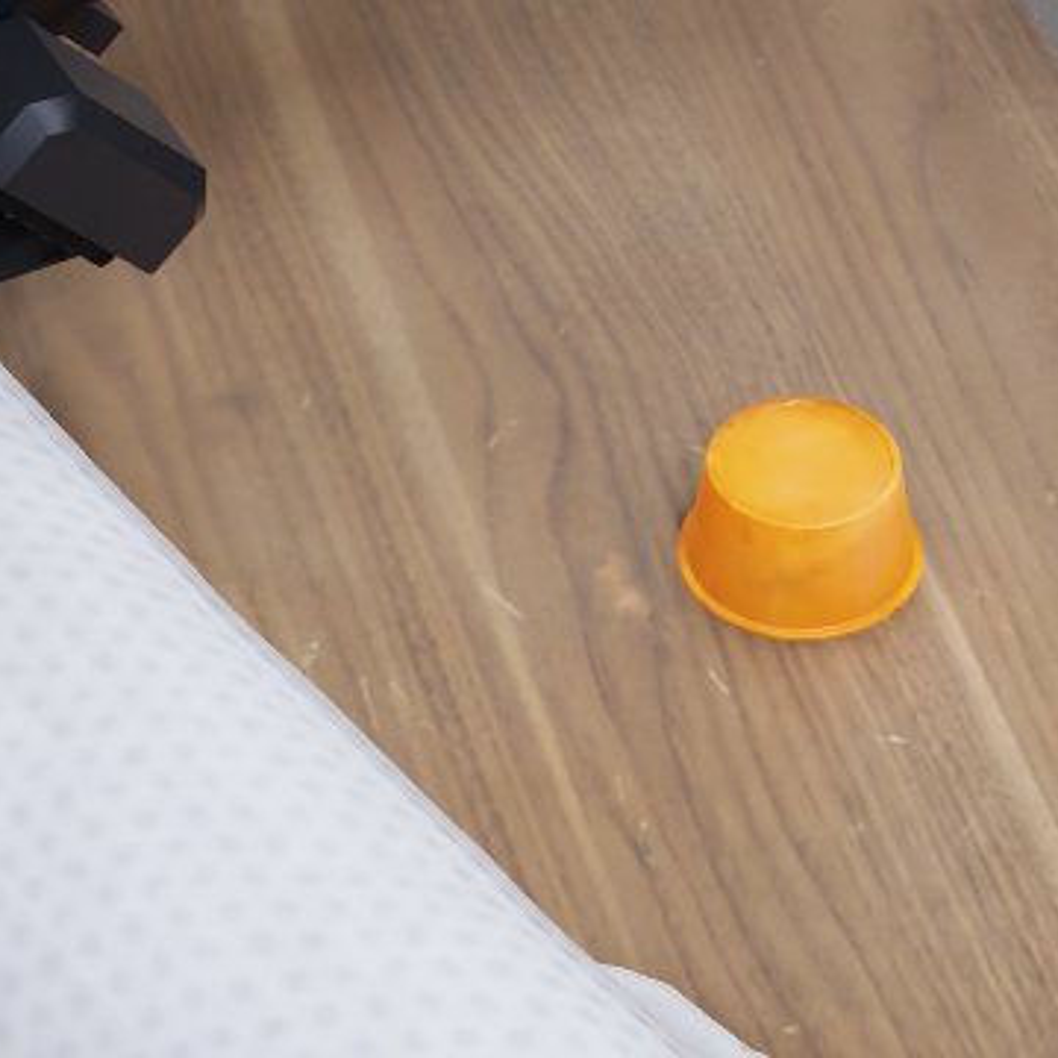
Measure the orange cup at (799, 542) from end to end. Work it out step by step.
Physical size: about 6.3 cm
Edge pixels: (799, 397), (799, 639)
Size in pixels = 639 - 397 = 242 px
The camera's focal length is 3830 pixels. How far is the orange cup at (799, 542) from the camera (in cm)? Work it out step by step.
Distance = focal length * physical size / size in pixels = 3830 * 6.3 / 242 = 99.7 cm
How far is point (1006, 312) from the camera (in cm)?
103.9
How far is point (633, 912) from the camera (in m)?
0.886
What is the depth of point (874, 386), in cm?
101.8
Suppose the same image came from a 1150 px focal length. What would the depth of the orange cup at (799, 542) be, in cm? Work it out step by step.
Distance = focal length * physical size / size in pixels = 1150 * 6.3 / 242 = 29.9 cm
